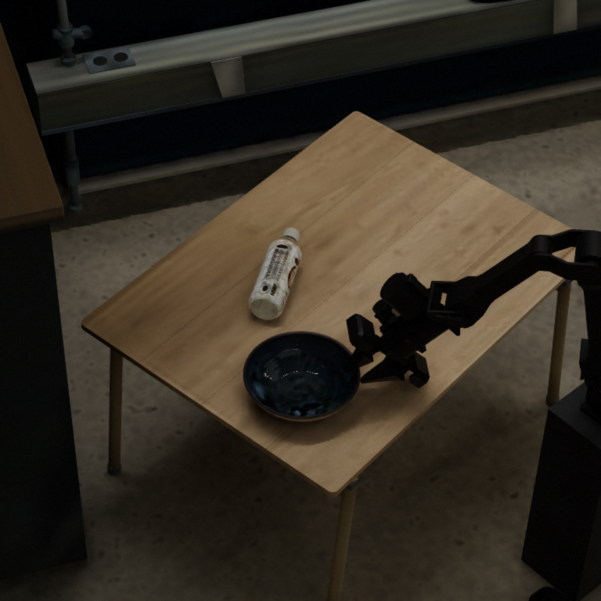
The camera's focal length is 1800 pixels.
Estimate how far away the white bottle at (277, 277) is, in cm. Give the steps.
Real span ≈ 6.4 cm
Opposite edges: (259, 271), (292, 283)
Apparent span = sqrt((292 - 259)^2 + (283 - 271)^2) = 35 px
Distance from the camera = focal length * real span / apparent span = 1800 * 6.4 / 35 = 329.1 cm
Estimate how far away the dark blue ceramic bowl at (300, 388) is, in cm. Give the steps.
Real span ≈ 20.5 cm
Opposite edges: (243, 376), (360, 376)
Apparent span = 360 - 243 = 117 px
Distance from the camera = focal length * real span / apparent span = 1800 * 20.5 / 117 = 315.4 cm
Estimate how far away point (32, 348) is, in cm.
300.9
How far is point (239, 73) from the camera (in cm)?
391.1
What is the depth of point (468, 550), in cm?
349.8
